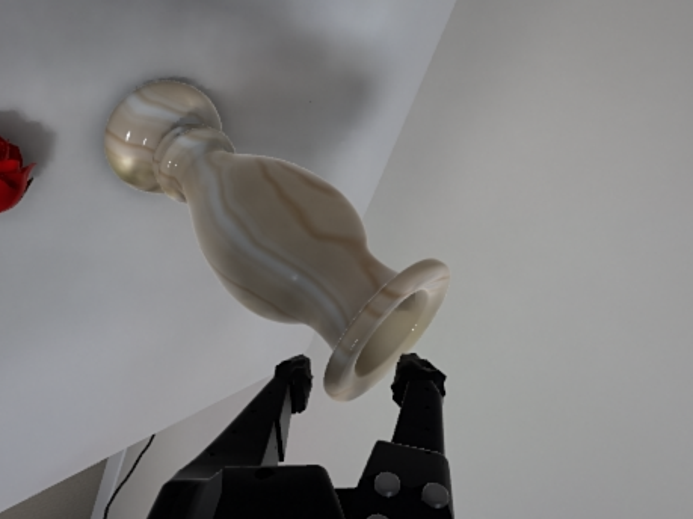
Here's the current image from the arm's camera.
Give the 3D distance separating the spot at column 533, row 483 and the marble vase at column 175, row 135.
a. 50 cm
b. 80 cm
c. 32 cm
b.
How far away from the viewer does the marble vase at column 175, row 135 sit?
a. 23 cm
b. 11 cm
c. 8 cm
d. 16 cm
a.
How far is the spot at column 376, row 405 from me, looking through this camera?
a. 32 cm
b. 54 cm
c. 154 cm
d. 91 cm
d.
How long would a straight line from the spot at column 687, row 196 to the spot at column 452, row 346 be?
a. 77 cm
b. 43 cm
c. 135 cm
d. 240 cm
b.
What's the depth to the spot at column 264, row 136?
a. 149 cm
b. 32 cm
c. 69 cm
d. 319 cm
b.
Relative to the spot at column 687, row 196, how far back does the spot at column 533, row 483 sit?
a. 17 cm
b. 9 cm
a.
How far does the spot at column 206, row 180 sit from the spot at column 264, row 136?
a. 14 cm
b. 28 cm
a.
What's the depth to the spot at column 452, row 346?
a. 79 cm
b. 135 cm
a.
